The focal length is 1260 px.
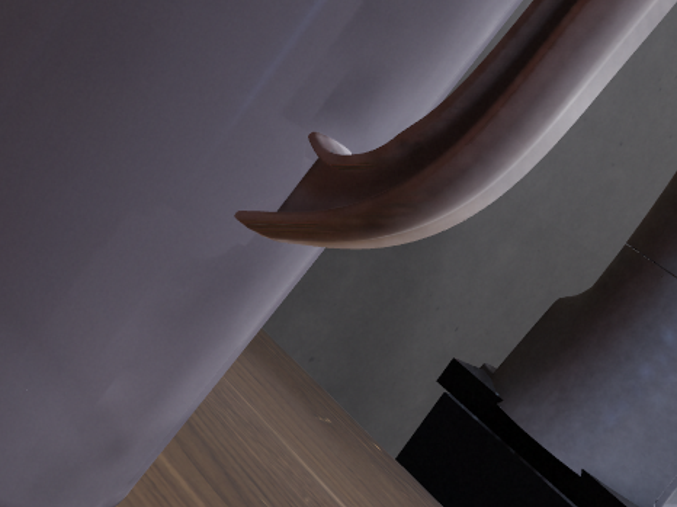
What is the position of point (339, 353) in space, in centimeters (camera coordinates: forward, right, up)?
(157.0, 0.0, -12.2)

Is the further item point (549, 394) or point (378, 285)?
point (378, 285)

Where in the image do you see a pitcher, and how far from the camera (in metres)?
[37,241], 0.286 metres

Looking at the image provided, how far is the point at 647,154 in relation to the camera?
179.1 centimetres

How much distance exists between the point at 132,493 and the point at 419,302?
1239mm

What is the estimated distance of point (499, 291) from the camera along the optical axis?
5.681ft

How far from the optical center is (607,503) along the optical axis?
82.4 centimetres

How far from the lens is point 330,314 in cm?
151.5

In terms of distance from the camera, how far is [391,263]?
1.54 metres

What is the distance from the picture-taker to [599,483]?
2.723ft

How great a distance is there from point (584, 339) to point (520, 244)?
0.85m

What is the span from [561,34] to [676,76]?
153.6 cm

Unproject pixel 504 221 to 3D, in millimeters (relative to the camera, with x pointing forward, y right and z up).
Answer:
(1650, 213, 42)

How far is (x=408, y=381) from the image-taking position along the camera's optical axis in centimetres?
170.7

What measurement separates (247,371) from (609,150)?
120.4 cm

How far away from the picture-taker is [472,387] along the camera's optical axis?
894 mm
